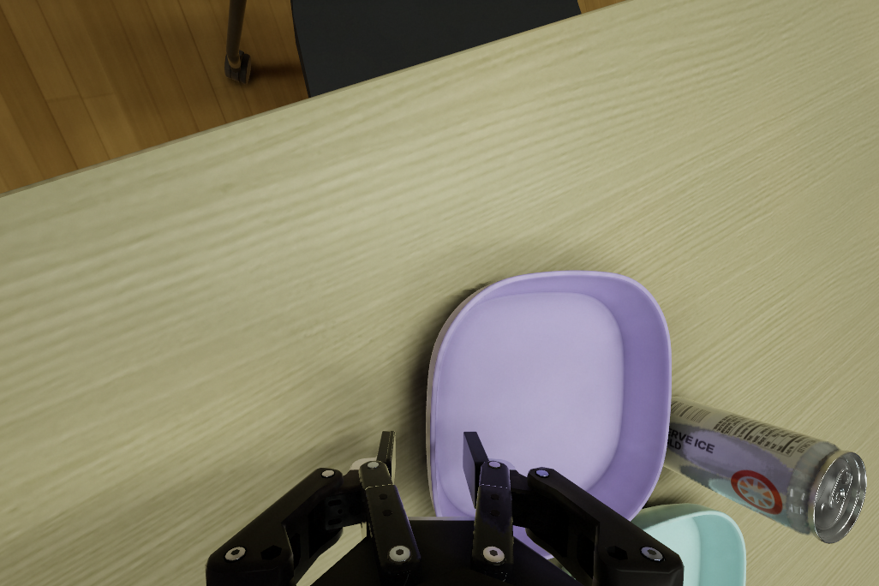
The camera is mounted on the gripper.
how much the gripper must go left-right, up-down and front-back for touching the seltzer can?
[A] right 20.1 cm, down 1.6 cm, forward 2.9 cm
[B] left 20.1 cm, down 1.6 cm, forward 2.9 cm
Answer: [A] right 20.1 cm, down 1.6 cm, forward 2.9 cm
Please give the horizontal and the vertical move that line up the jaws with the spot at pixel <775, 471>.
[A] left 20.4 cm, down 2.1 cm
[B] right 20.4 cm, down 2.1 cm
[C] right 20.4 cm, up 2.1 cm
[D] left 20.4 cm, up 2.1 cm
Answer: [B] right 20.4 cm, down 2.1 cm
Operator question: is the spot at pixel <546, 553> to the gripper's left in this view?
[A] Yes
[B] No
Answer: [B] No
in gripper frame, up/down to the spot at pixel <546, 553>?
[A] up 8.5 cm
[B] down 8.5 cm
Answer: [B] down 8.5 cm
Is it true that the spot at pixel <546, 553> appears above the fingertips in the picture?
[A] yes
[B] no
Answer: [B] no
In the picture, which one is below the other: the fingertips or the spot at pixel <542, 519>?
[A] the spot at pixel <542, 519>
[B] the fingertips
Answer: [A] the spot at pixel <542, 519>
